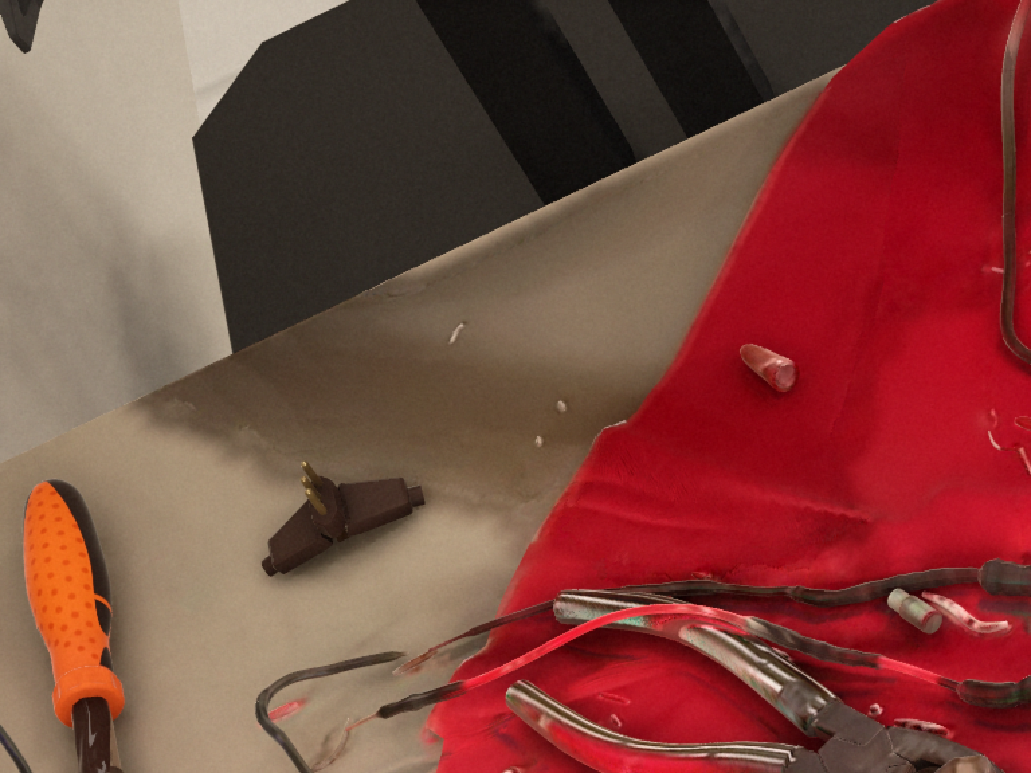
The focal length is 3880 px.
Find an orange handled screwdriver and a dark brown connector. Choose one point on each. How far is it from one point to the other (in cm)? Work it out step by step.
Orange handled screwdriver: pixel (91, 698), depth ≈ 145.5 cm
Dark brown connector: pixel (361, 509), depth ≈ 147.2 cm
Difference across the image ≈ 12.2 cm
Depth difference = 147.2 - 145.5 = 1.7 cm
Distance = √(difference across the image² + depth difference²) = √(12.2² + 1.7²) = 12.3 cm
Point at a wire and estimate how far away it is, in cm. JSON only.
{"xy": [1019, 22], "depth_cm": 145.8}
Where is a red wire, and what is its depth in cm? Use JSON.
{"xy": [982, 694], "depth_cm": 130.1}
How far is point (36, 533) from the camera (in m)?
1.51
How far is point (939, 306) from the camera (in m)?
1.44
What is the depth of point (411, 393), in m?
1.52
